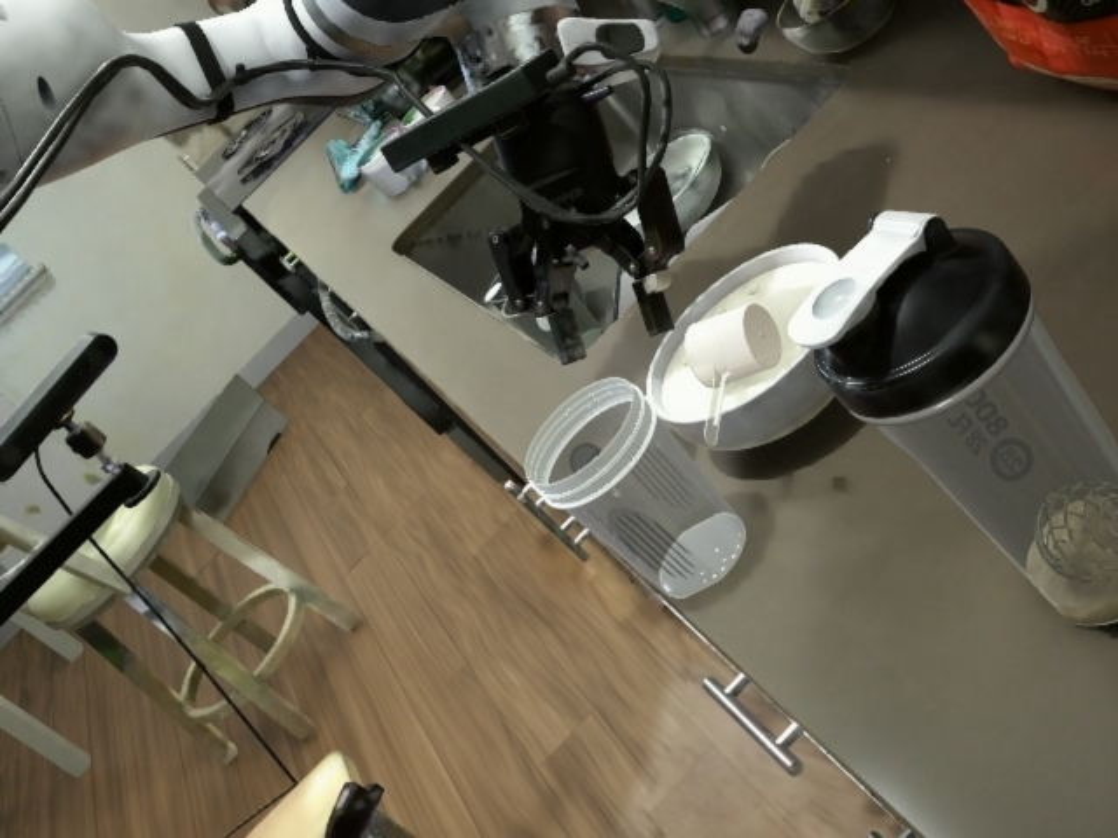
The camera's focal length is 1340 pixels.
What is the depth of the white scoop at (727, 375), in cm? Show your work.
Physical size ≈ 5.3 cm
Edge pixels: (698, 382), (777, 364)
Apparent size = sqrt((777 - 698)^2 + (382 - 364)^2) = 81 px
Distance = focal length * physical size / apparent size = 1340 * 5.3 / 81 = 87.7 cm
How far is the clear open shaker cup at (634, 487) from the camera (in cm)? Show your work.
Physical size ≈ 15.2 cm
Edge pixels: (557, 410), (723, 576)
Apparent size = sqrt((723 - 557)^2 + (576 - 410)^2) = 235 px
Distance = focal length * physical size / apparent size = 1340 * 15.2 / 235 = 86.7 cm
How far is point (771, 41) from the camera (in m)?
1.435
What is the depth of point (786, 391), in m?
0.855
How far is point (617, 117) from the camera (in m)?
1.944
